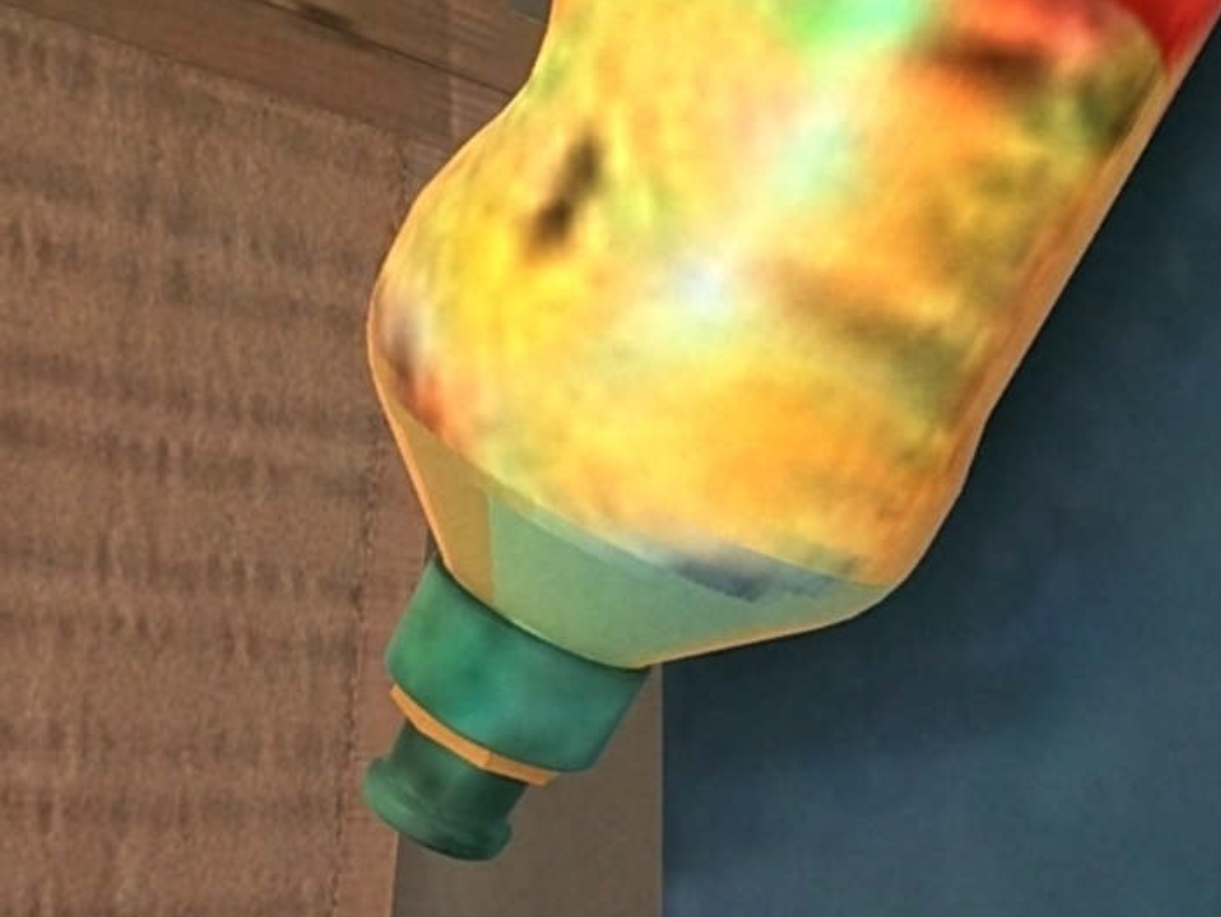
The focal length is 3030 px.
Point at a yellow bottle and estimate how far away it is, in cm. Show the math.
Location: (840, 162)
Opposite edges: (530, 77), (1026, 349)
Span in pixels = √((1026 - 530)² + (349 - 77)²) = 566 px
Real span ≈ 5.4 cm
Depth = focal length · real span / span in pixels = 3030 · 5.4 / 566 = 28.9 cm
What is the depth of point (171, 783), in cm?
111.9
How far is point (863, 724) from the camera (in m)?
0.327
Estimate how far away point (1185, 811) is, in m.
0.308
